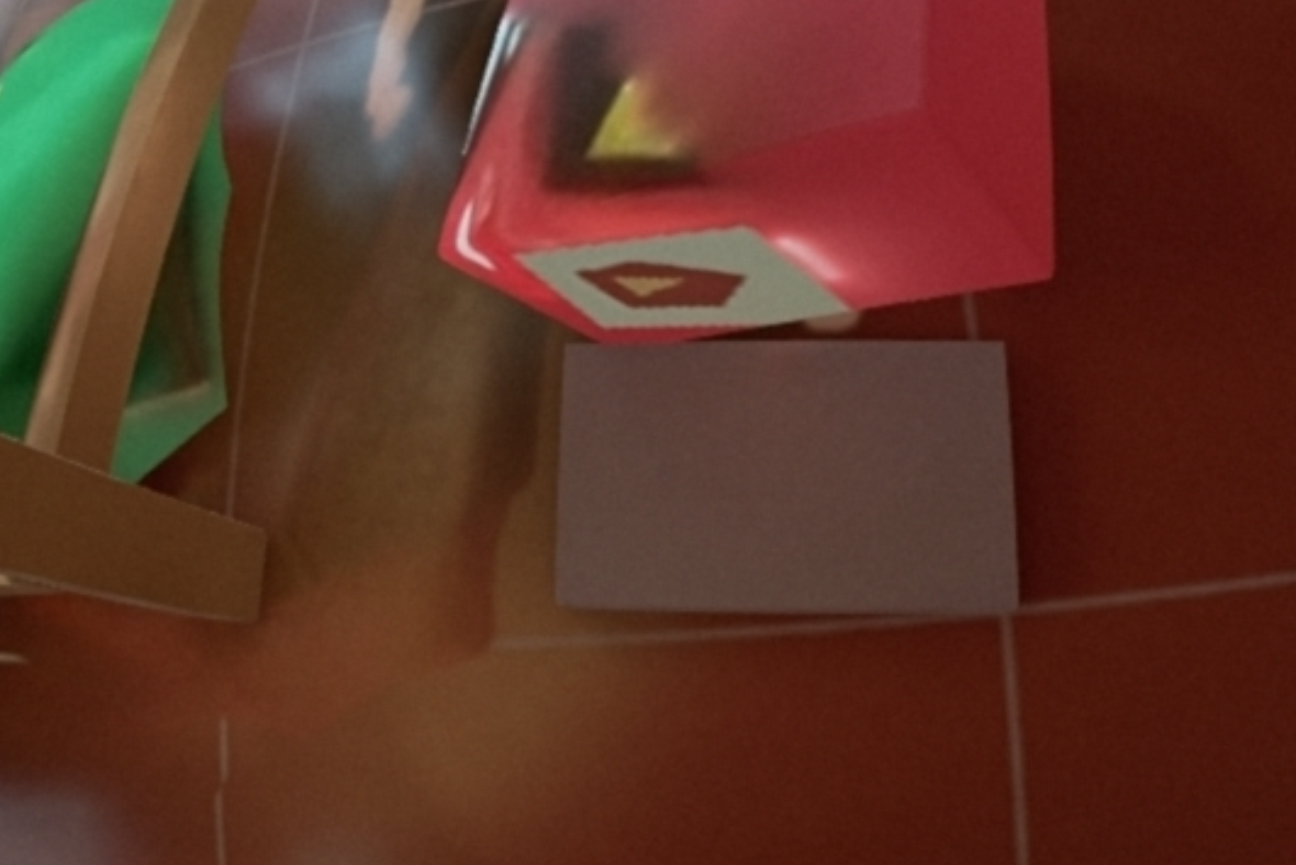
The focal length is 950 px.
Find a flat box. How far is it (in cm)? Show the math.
Pixel: (827, 488)
Edges: (557, 477), (1013, 477)
Size in the image = 1013 - 557 = 456 px
Physical size: about 14.9 cm
Distance = focal length * physical size / size in the image = 950 * 14.9 / 456 = 31.0 cm
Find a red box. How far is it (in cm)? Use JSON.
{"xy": [766, 35], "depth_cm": 21.1}
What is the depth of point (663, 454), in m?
0.31
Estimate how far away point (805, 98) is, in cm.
19.8
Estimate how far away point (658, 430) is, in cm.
31.1
